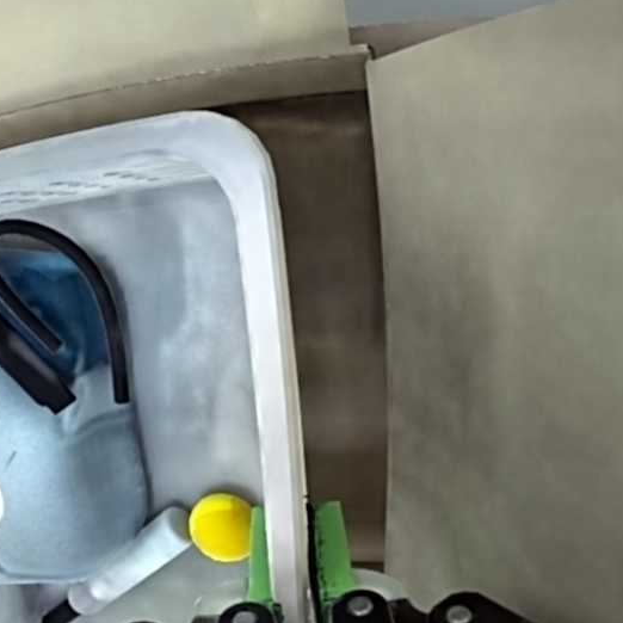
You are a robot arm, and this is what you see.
Question: Tell me the sideways offset of the small yellow ovoid relative to the end effector.
Answer: Left 19 millimeters.

Question: Estimate the distance between the camera and the small yellow ovoid.
Answer: 180 millimeters.

